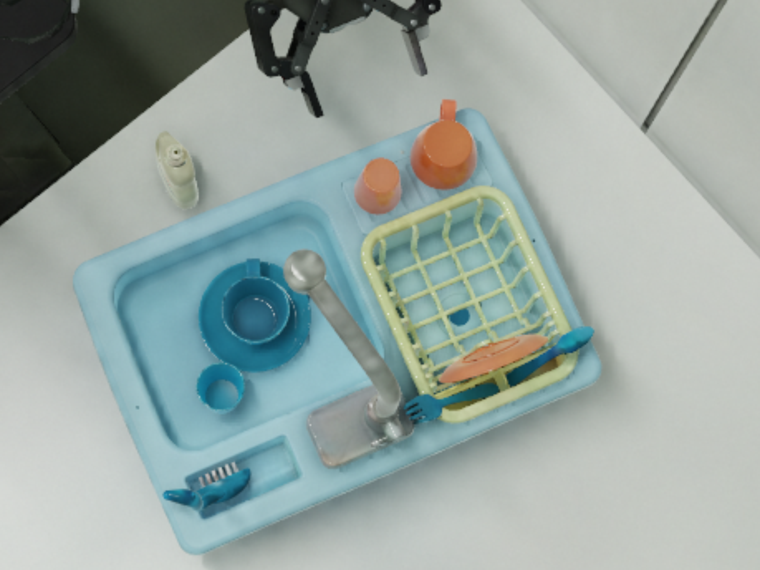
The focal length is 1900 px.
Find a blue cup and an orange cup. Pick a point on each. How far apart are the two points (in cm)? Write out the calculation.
Blue cup: at (257, 322), depth ≈ 166.3 cm
Orange cup: at (446, 138), depth ≈ 161.5 cm
Gap across the image ≈ 22.8 cm
Depth gap = 166.3 - 161.5 = 4.8 cm
Total distance = √(gap across the image² + depth gap²) = √(22.8² + 4.8²) = 23.3 cm
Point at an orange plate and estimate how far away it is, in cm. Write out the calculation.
Location: (505, 355)
Edges: (438, 378), (544, 336)
Span in pixels = √((544 - 438)² + (378 - 336)²) = 114 px
True span ≈ 9.6 cm
Distance from the camera = focal length · true span / span in pixels = 1900 · 9.6 / 114 = 160.0 cm
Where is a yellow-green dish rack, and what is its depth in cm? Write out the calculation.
Location: (464, 415)
Edges: (426, 207), (513, 400)
Span in pixels = √((513 - 426)² + (400 - 207)²) = 212 px
True span ≈ 18.1 cm
Distance from the camera = focal length · true span / span in pixels = 1900 · 18.1 / 212 = 162.2 cm
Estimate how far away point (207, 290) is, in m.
1.665
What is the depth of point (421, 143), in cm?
161.7
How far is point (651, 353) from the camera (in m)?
1.724
